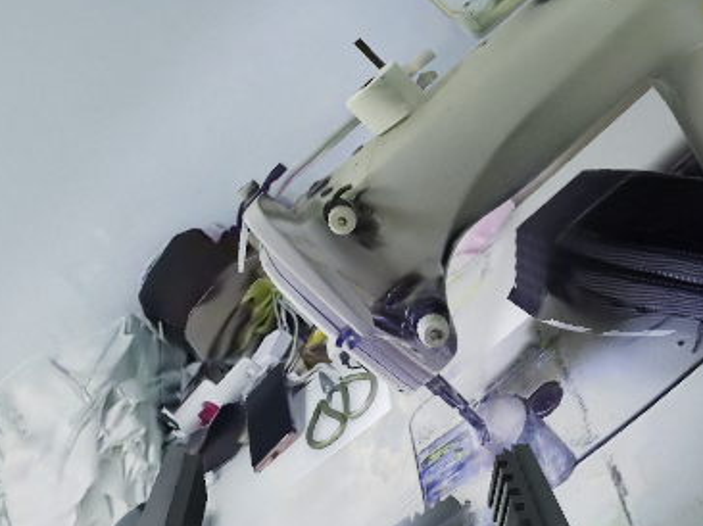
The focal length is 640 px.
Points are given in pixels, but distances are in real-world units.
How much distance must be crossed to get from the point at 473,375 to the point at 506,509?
44.7 centimetres

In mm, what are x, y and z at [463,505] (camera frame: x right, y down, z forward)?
(80, 169, 419)

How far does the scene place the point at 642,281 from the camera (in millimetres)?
406

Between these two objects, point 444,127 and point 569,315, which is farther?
point 569,315

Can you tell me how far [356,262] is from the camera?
15.07 inches

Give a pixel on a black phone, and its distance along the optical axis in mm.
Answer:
(281, 421), 741 mm

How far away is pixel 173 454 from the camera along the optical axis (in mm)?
110

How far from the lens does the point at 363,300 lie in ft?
1.284

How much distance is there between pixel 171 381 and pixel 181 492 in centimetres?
92.9

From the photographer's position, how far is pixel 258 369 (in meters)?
0.927

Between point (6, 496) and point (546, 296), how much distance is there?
2.868 feet

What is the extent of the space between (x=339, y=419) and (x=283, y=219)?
34.0cm

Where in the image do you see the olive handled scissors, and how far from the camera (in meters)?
(331, 440), 0.632 meters

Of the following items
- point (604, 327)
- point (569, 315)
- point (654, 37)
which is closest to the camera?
point (654, 37)

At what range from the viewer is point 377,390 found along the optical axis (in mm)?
648

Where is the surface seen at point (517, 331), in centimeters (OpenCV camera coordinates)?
(14.6, 5.8, 54.0)

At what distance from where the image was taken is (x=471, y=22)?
1.321ft

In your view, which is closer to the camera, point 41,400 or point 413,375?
point 413,375

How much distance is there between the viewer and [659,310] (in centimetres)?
40.0
